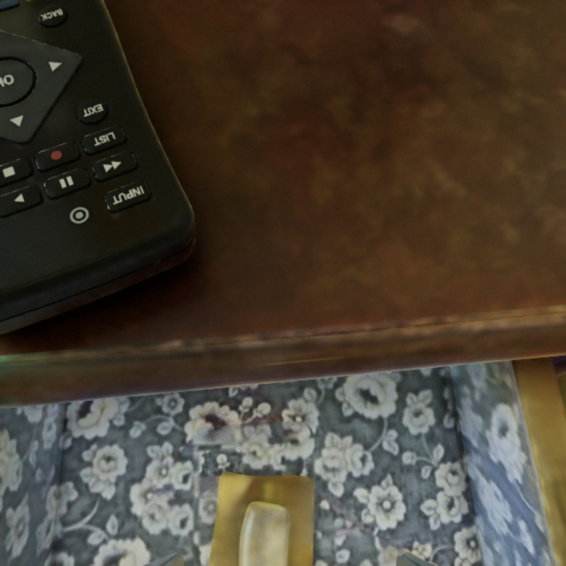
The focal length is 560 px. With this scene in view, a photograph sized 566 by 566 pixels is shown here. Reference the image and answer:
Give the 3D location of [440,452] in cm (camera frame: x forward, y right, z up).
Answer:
(20.9, 5.9, -6.3)

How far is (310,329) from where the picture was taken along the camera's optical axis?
13.3 cm

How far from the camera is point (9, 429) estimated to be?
0.163 meters

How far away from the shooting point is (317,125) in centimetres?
15.6

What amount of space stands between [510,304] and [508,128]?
0.175 ft

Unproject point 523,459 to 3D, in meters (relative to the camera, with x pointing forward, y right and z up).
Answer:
(0.163, 0.070, -0.051)

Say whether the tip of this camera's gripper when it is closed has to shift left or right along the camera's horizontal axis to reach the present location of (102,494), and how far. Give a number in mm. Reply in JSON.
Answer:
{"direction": "left", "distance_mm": 66}

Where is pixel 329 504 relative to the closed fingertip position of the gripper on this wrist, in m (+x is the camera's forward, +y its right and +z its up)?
(0.052, 0.015, -0.004)

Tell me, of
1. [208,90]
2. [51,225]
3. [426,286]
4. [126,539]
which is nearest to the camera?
[51,225]

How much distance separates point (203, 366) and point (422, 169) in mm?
78

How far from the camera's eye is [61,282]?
11.1 centimetres

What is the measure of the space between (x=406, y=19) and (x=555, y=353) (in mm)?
108

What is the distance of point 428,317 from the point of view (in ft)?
0.443

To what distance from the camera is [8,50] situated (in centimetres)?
13.0

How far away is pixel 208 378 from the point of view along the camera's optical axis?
5.29 inches

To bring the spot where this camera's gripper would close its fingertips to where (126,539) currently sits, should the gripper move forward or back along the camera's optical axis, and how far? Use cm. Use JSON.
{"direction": "forward", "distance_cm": 4.6}

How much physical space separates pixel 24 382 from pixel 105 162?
0.055 m

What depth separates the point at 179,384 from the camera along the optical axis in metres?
0.134

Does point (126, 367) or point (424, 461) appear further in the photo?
point (424, 461)

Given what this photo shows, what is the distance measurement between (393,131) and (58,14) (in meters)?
0.090

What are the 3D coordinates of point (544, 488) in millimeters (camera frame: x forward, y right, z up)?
(154, 72, -57)

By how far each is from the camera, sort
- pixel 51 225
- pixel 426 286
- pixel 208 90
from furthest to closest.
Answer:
pixel 208 90, pixel 426 286, pixel 51 225

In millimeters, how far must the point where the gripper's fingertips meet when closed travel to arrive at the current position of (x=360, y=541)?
56

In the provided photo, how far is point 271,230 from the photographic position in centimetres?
14.3

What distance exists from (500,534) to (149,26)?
19.4 cm

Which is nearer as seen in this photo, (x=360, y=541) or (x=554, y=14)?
(x=554, y=14)

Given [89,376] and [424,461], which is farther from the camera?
[424,461]
